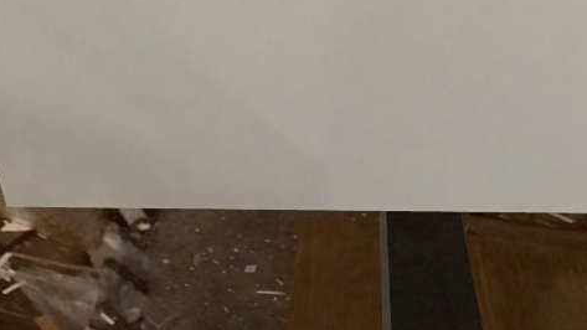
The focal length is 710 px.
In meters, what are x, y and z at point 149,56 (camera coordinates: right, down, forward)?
(-0.020, -0.015, 0.100)

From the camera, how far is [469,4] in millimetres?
92

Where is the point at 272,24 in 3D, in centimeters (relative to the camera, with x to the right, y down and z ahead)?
(-0.3, -1.9, 9.6)

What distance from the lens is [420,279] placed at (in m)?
0.356

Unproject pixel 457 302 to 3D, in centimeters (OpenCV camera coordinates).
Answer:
(7.9, 6.5, 34.2)

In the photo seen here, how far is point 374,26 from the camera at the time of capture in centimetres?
9.5

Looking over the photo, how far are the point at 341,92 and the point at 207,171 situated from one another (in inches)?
0.97

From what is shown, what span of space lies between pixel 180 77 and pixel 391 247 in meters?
0.289

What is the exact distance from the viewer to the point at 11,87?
0.344 ft

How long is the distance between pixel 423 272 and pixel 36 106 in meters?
0.281

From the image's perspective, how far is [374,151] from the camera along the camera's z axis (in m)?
0.105

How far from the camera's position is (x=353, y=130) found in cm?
10.4

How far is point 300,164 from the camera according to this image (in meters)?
0.108

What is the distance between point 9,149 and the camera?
0.111 metres

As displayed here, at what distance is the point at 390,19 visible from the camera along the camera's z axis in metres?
0.094
